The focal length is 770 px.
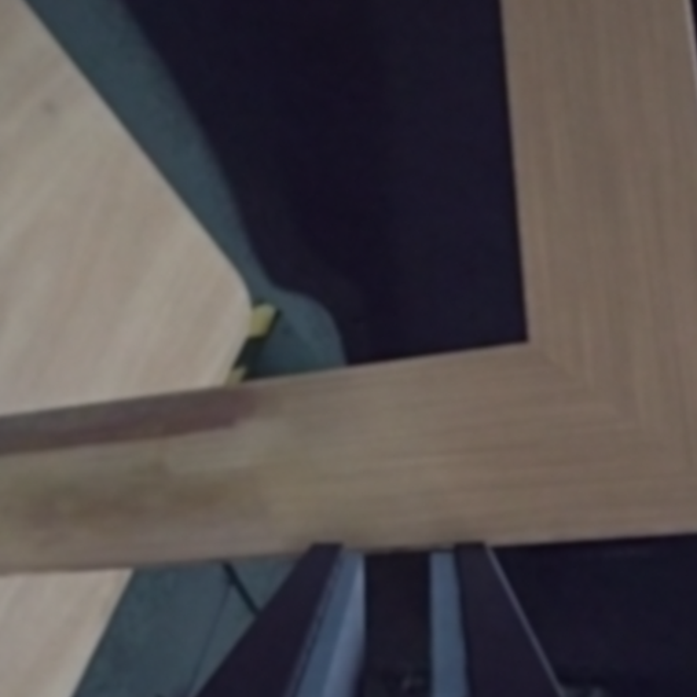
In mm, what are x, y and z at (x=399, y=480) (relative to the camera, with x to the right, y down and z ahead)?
(7, 17, 99)

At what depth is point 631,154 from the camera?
9.9 centimetres

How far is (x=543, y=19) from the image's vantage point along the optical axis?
0.360ft

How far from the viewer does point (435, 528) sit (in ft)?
0.31

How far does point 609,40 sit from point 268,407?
0.224ft

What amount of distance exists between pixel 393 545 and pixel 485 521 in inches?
0.49

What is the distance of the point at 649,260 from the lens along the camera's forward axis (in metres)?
0.09

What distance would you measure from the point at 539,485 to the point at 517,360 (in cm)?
1.6

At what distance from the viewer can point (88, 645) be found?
343 mm

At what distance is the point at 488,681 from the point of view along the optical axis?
0.06 meters

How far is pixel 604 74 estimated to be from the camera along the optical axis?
0.341ft

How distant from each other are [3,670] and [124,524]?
0.25 meters

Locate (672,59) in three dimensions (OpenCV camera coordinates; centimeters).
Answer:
(4.3, -3.8, 10.1)

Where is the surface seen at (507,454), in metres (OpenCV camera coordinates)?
(0.020, 0.014, 0.094)

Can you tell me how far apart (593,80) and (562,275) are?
0.091ft

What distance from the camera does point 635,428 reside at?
8.9 cm

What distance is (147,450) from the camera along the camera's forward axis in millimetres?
115
